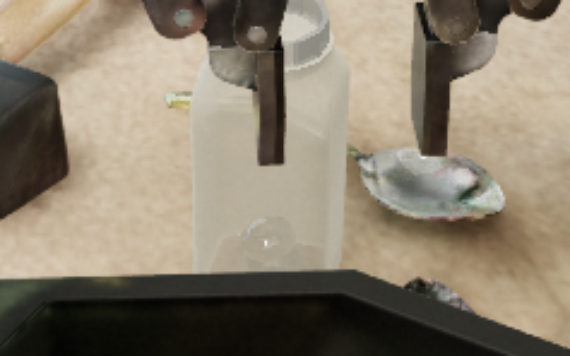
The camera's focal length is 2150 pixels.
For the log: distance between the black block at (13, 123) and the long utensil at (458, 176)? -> Approximately 15.5 cm.
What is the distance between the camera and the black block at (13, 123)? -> Approximately 71.7 cm.
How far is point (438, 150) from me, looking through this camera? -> Approximately 58.0 cm.
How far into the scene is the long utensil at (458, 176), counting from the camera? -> Approximately 74.7 cm.
